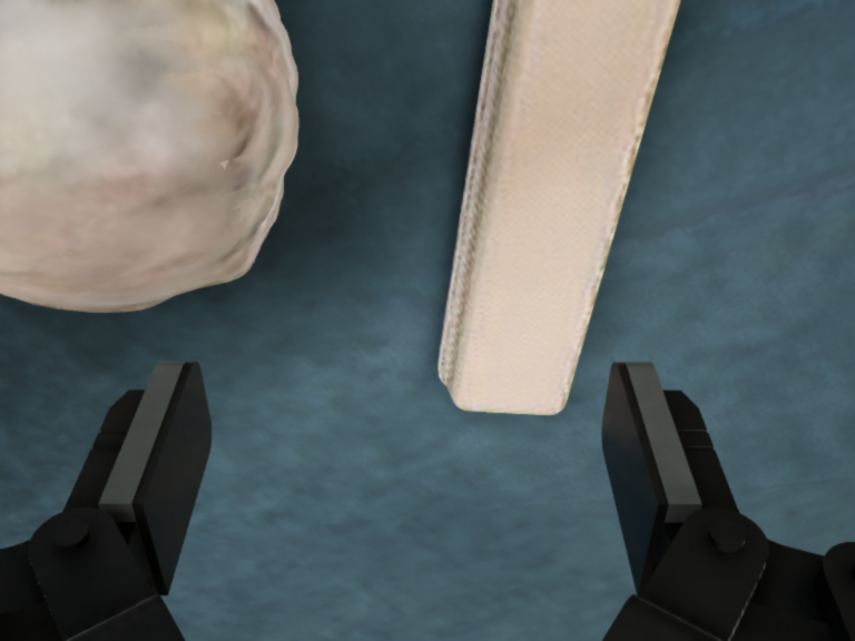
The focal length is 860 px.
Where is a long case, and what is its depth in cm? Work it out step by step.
Position in the image: (577, 158)
Opposite edges: (472, 189), (620, 212)
Size in the image = sqrt((620 - 472)**2 + (212 - 189)**2) = 150 px
Actual size ~ 4.7 cm
Distance from the camera = focal length * actual size / size in the image = 860 * 4.7 / 150 = 26.9 cm
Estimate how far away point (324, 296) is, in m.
0.315
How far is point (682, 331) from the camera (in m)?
0.331
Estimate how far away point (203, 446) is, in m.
0.164
